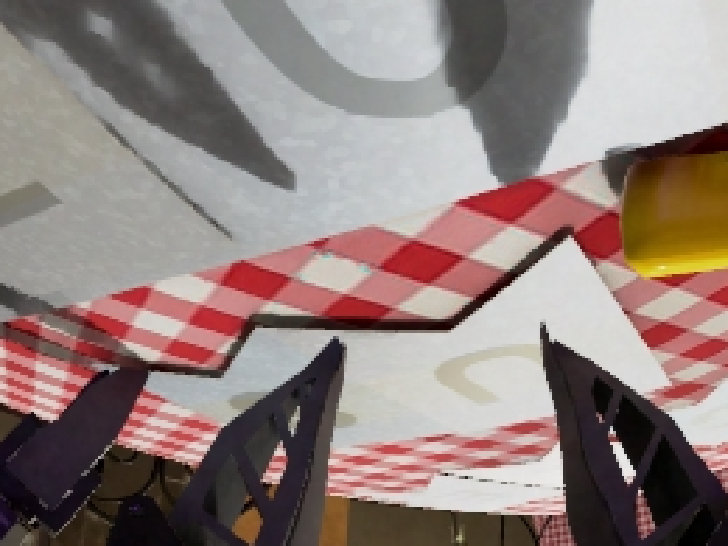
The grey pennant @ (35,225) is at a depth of 179 mm.
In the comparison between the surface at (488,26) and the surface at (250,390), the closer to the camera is the surface at (488,26).
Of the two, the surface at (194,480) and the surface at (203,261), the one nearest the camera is the surface at (194,480).
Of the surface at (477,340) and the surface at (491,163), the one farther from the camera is the surface at (477,340).
